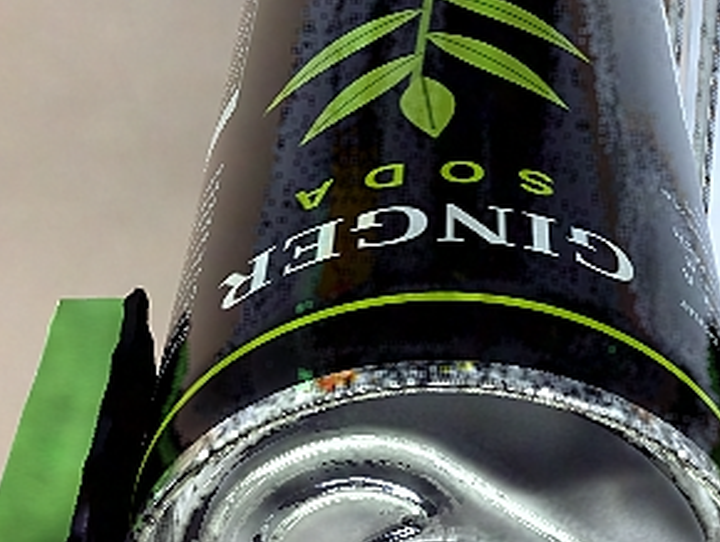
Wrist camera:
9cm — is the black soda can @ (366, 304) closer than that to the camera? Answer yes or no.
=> no
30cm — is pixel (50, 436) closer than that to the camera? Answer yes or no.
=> yes
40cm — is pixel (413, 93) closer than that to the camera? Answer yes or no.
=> yes
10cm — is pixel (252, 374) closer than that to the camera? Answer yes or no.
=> no
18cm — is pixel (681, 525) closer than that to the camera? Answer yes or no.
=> yes
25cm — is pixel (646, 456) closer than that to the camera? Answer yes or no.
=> yes
